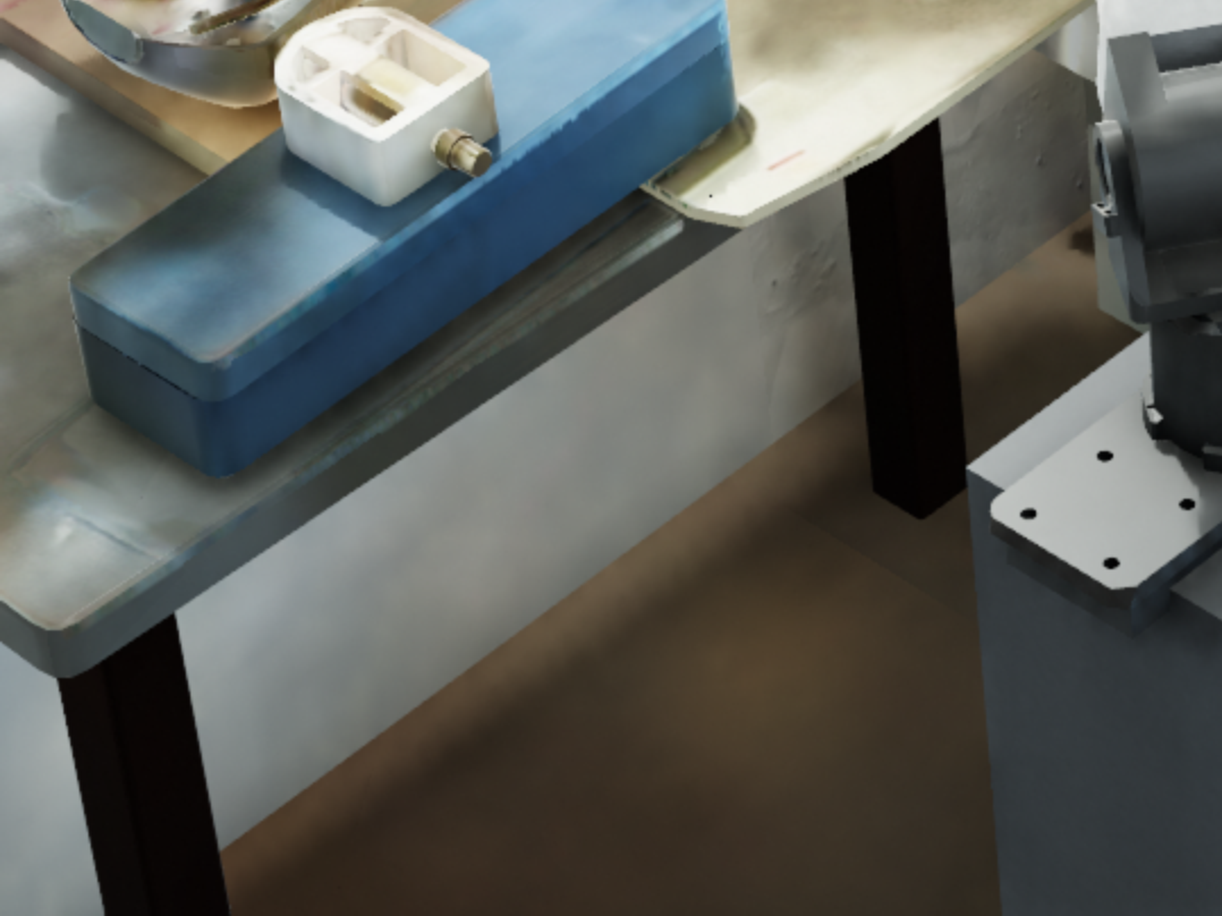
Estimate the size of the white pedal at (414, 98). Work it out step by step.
Real span ≈ 8.7 cm
Edges: (283, 122), (491, 85)
Span in pixels = √((491 − 283)² + (122 − 85)²) = 211 px
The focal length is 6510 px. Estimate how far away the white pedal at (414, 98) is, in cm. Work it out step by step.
Depth = focal length × real span / span in pixels = 6510 × 8.7 / 211 = 268.4 cm
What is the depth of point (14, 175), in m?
2.77
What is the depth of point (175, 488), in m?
2.61
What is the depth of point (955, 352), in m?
3.55
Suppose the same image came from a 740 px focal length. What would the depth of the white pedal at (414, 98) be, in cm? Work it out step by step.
Depth = focal length × real span / span in pixels = 740 × 8.7 / 211 = 30.5 cm
